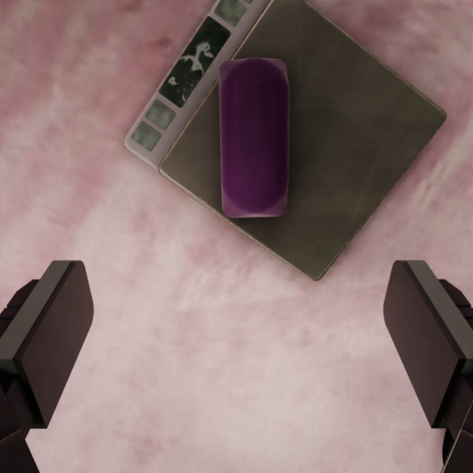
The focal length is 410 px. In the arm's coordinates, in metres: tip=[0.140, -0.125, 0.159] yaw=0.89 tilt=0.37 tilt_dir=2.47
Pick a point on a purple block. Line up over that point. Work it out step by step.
Purple block: at (252, 86)
Spot straight below the gripper: (238, 227)
Gap right in the picture: about 0.005 m
Gap up in the picture: about 0.058 m
Picture right, in the arm's axes = (cos(yaw), sin(yaw)) = (cos(0.89), sin(0.89)) = (0.629, 0.777)
Picture up, in the arm's axes = (-sin(yaw), cos(yaw)) = (-0.777, 0.629)
Move = gap right * picture right + gap up * picture up = 0.005 * (0.629, 0.777) + 0.058 * (-0.777, 0.629) = (-0.042, 0.040) m
New position = tip + move = (0.140, -0.125) + (-0.042, 0.040) = (0.098, -0.085) m
Length of the move = sqrt((-0.042)^2 + 0.040^2) = 0.058 m
Lined up before moving (within 0.02 m)? 0.058 >= 0.02, so no
